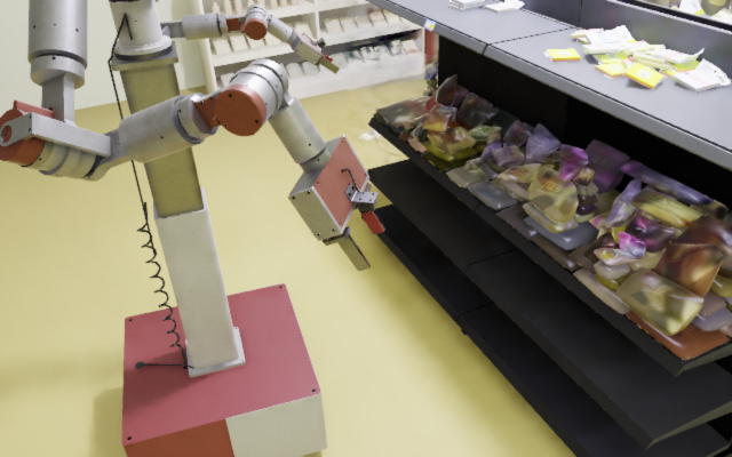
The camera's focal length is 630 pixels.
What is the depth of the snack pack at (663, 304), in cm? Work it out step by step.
Physical size ≈ 19.8 cm
Opposite edges: (623, 282), (691, 320)
Size in the image = √((691 - 623)² + (320 - 282)²) = 78 px
Distance from the camera = focal length · physical size / size in the image = 630 · 19.8 / 78 = 159.9 cm
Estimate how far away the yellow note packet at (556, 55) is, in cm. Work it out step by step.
Physical size ≈ 9.2 cm
Opposite edges: (545, 55), (579, 55)
Size in the image = 579 - 545 = 34 px
Distance from the camera = focal length · physical size / size in the image = 630 · 9.2 / 34 = 170.5 cm
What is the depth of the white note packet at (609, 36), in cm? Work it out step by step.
Physical size ≈ 11.8 cm
Opposite edges: (587, 41), (629, 32)
Size in the image = √((629 - 587)² + (41 - 32)²) = 43 px
Distance from the camera = focal length · physical size / size in the image = 630 · 11.8 / 43 = 172.9 cm
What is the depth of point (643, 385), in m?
1.824
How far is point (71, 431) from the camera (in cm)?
220.5
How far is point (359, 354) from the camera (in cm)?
246.0
